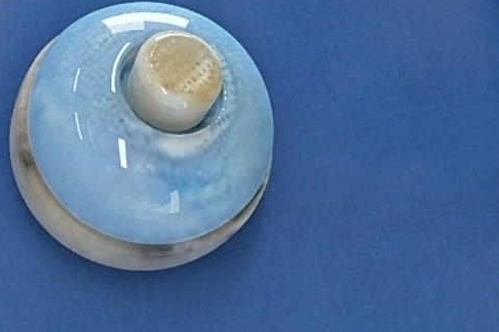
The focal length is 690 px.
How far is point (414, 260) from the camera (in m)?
0.191
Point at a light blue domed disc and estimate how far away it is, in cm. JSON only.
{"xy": [117, 143], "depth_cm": 14.1}
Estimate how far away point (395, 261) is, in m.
0.189
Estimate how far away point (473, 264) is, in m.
0.196
